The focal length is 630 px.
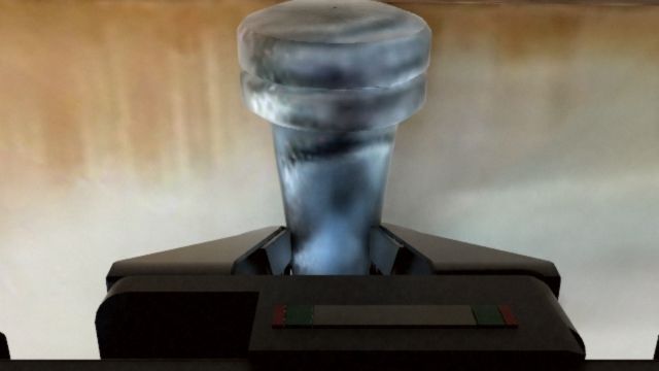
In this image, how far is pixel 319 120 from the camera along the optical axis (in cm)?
13.5

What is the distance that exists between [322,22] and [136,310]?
0.236ft

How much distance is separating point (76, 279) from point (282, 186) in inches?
3.73

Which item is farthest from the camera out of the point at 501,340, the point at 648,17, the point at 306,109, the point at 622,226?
the point at 622,226

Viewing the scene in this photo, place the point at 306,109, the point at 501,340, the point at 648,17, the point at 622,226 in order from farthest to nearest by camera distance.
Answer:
the point at 622,226
the point at 648,17
the point at 306,109
the point at 501,340

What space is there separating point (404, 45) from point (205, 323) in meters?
0.072

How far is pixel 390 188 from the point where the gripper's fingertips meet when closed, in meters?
0.031

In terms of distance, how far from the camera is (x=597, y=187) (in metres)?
0.196

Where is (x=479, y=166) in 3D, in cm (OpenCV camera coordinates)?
(4.6, -0.6, 19.5)

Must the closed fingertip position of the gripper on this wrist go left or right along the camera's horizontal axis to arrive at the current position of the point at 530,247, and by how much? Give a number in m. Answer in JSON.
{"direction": "right", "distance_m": 0.065}

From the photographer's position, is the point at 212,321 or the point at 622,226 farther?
the point at 622,226

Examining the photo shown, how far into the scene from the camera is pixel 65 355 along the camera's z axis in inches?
8.77

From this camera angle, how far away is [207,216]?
203mm

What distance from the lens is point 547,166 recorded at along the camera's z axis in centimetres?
19.4

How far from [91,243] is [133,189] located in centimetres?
2.5

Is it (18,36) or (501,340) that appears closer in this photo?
(501,340)

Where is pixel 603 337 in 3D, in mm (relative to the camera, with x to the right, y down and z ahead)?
(94, 52, 216)

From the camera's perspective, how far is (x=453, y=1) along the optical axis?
182mm

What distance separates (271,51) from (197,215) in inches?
3.36

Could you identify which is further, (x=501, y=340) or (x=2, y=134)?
(x=2, y=134)

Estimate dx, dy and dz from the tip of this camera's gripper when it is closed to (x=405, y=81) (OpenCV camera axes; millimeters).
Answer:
(16, -42, -40)

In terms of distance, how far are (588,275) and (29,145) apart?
7.21 inches

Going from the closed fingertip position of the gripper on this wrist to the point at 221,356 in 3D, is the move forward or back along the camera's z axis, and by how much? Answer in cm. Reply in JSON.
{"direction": "back", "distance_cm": 8.2}

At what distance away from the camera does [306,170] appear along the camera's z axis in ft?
0.492

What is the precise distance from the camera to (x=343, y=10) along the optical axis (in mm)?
143

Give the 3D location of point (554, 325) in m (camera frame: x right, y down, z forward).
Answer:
(0.031, 0.019, 0.086)

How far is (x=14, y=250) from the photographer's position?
0.208 meters
